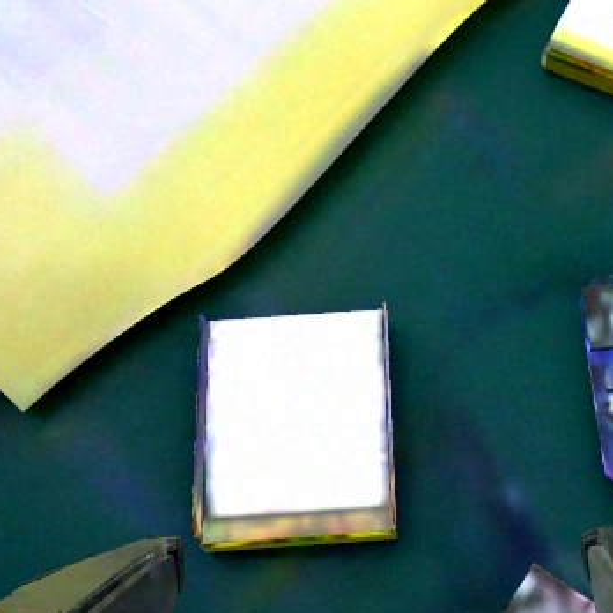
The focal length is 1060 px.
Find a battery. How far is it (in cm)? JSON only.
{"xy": [280, 384], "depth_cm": 15.1}
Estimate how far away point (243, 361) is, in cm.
15.3
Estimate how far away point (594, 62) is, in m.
0.17
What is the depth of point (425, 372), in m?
0.16
